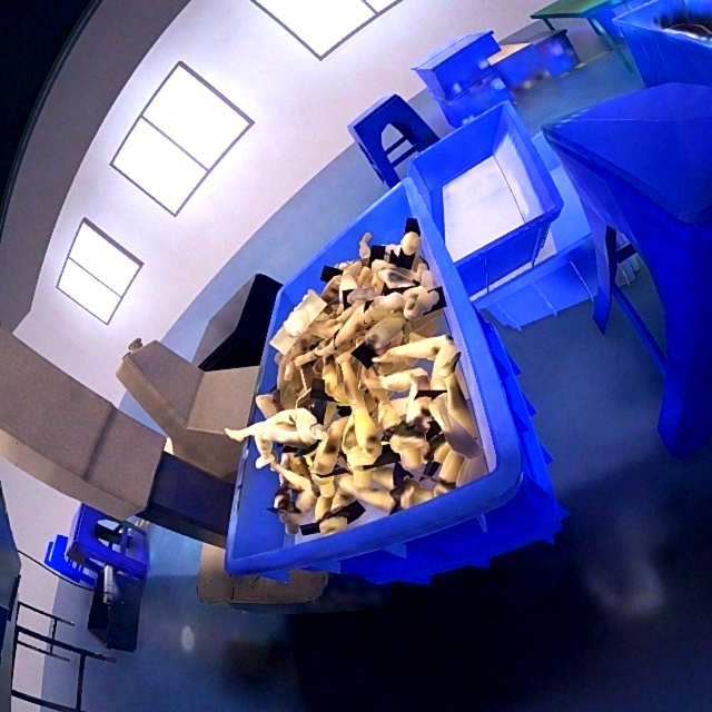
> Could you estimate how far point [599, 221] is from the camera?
0.417 m
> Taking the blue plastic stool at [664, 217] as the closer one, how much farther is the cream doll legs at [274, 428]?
0.190 m
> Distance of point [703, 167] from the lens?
0.192 m
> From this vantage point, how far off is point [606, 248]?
0.450 m
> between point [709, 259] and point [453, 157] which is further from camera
point [453, 157]
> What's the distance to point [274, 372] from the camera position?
0.659 m
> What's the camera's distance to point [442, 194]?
1.163 m
